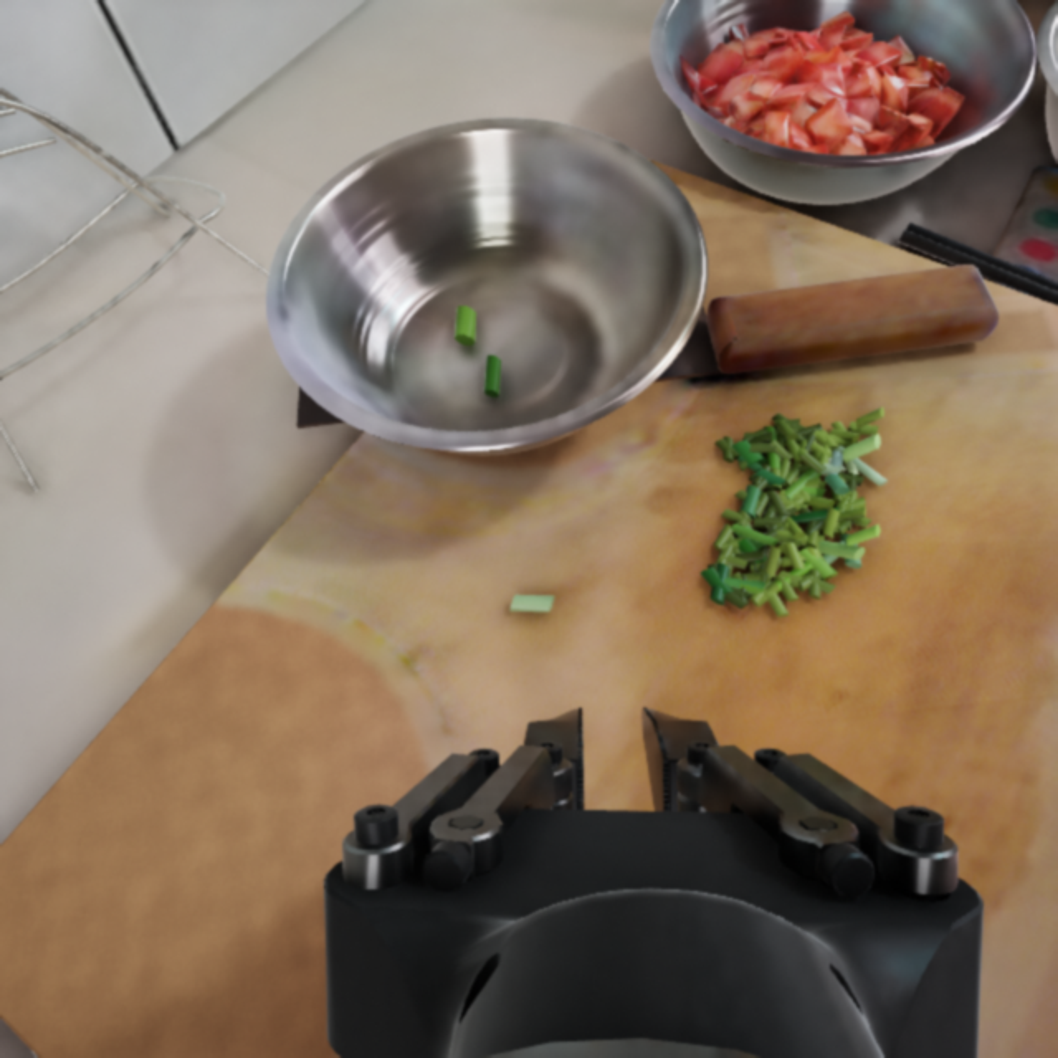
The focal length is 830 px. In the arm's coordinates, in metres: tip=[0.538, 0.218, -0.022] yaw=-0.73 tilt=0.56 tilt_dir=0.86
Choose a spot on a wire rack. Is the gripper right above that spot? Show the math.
Wire rack: pixel (9, 101)
Spot straight below the gripper: (609, 757)
Error right in the picture ≈ -0.226 m
Error up in the picture ≈ 0.230 m
Picture right, in the arm's axes = (cos(yaw), sin(yaw)) = (cos(-0.73), sin(-0.73)) = (0.745, -0.667)
Picture up, in the arm's axes = (-sin(yaw), cos(yaw)) = (0.667, 0.745)
Move = error right · picture right + error up · picture up = -0.226 · (0.745, -0.667) + 0.230 · (0.667, 0.745) = (-0.015, 0.322) m
New position = tip + move = (0.538, 0.218) + (-0.015, 0.322) = (0.523, 0.540) m
Length of the move = √((-0.015)² + 0.322²) = 0.322 m
Lined up (within 0.02 m)? 0.322 ≥ 0.02, so no
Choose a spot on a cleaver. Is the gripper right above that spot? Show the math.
Cleaver: pixel (724, 326)
Spot straight below the gripper: (609, 757)
Error right in the picture ≈ 0.051 m
Error up in the picture ≈ 0.169 m
Picture right, in the arm's axes = (cos(yaw), sin(yaw)) = (cos(-0.73), sin(-0.73)) = (0.745, -0.667)
Picture up, in the arm's axes = (-sin(yaw), cos(yaw)) = (0.667, 0.745)
Move = error right · picture right + error up · picture up = 0.051 · (0.745, -0.667) + 0.169 · (0.667, 0.745) = (0.151, 0.092) m
New position = tip + move = (0.538, 0.218) + (0.151, 0.092) = (0.689, 0.310) m
Length of the move = √(0.151² + 0.092²) = 0.177 m
Lined up (within 0.02 m)? 0.177 ≥ 0.02, so no
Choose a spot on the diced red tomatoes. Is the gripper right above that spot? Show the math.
Diced red tomatoes: pixel (926, 121)
Spot straight below the gripper: (609, 757)
Error right in the picture ≈ 0.168 m
Error up in the picture ≈ 0.318 m
Picture right, in the arm's axes = (cos(yaw), sin(yaw)) = (cos(-0.73), sin(-0.73)) = (0.745, -0.667)
Picture up, in the arm's axes = (-sin(yaw), cos(yaw)) = (0.667, 0.745)
Move = error right · picture right + error up · picture up = 0.168 · (0.745, -0.667) + 0.318 · (0.667, 0.745) = (0.337, 0.125) m
New position = tip + move = (0.538, 0.218) + (0.337, 0.125) = (0.875, 0.343) m
Length of the move = √(0.337² + 0.125²) = 0.359 m
Lined up (within 0.02 m)? 0.359 ≥ 0.02, so no
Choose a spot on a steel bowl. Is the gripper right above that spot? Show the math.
Steel bowl: pixel (581, 222)
Spot straight below the gripper: (609, 757)
Error right in the picture ≈ -0.007 m
Error up in the picture ≈ 0.226 m
Picture right, in the arm's axes = (cos(yaw), sin(yaw)) = (cos(-0.73), sin(-0.73)) = (0.745, -0.667)
Picture up, in the arm's axes = (-sin(yaw), cos(yaw)) = (0.667, 0.745)
Move = error right · picture right + error up · picture up = -0.007 · (0.745, -0.667) + 0.226 · (0.667, 0.745) = (0.146, 0.173) m
New position = tip + move = (0.538, 0.218) + (0.146, 0.173) = (0.684, 0.391) m
Length of the move = √(0.146² + 0.173²) = 0.226 m
Lined up (within 0.02 m)? 0.226 ≥ 0.02, so no
